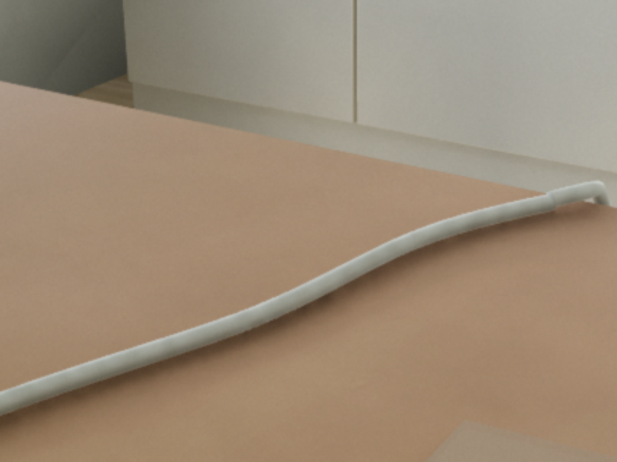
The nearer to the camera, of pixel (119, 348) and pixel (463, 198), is pixel (119, 348).
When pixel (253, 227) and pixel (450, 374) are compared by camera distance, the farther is pixel (253, 227).
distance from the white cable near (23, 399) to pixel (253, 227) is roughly 9 cm
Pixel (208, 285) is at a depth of 30 cm.
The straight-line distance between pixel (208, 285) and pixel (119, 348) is 3 cm.
